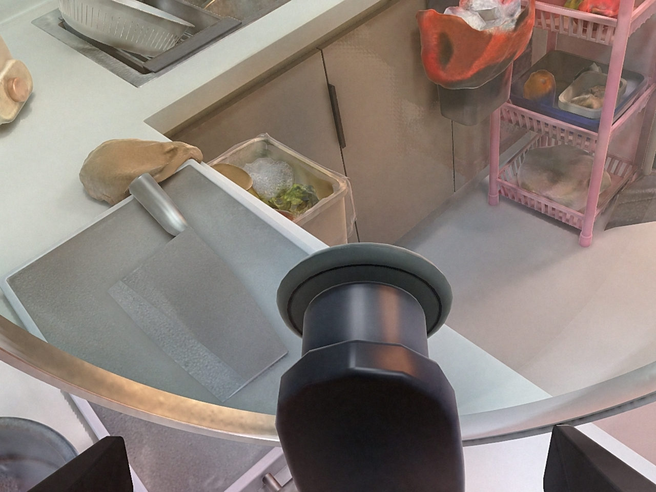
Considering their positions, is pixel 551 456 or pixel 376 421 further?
pixel 376 421

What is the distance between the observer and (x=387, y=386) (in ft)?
0.411

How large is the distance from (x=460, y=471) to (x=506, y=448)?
396mm

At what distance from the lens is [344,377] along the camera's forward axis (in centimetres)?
12.5

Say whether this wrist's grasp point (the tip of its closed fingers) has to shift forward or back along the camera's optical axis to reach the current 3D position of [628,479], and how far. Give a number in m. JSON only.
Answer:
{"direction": "back", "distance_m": 0.026}

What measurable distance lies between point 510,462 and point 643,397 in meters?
0.277

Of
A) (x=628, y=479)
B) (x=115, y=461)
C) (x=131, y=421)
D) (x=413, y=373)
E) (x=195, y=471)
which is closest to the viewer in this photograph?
(x=628, y=479)

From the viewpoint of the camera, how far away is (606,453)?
9.2 cm

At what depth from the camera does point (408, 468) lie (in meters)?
0.144

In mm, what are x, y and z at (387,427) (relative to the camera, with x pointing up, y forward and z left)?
(-39, 134, -13)

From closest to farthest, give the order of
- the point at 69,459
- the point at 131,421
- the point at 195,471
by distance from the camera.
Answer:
the point at 69,459 < the point at 195,471 < the point at 131,421

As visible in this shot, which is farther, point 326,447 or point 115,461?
point 326,447

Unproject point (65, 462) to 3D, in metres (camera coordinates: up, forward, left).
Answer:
(-0.169, 0.492, 0.205)

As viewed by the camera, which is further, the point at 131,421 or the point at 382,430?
the point at 131,421

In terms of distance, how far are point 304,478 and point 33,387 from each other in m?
0.571

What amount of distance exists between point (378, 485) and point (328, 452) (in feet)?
0.058

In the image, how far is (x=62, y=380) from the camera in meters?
0.251

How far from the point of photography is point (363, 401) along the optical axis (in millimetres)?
129

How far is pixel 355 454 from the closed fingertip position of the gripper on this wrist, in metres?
0.034

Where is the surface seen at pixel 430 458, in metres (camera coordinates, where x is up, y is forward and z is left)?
(-0.048, 0.141, -0.023)

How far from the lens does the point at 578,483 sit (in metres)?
0.093

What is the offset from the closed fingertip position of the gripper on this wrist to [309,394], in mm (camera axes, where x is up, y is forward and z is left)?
(7, 19, 5)

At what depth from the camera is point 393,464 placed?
0.144 metres

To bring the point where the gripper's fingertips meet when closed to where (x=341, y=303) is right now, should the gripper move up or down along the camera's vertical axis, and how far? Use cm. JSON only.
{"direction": "up", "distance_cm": 2.4}

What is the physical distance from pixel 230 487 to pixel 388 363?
0.422 metres

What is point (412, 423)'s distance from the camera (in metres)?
0.133

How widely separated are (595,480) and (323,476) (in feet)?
0.247
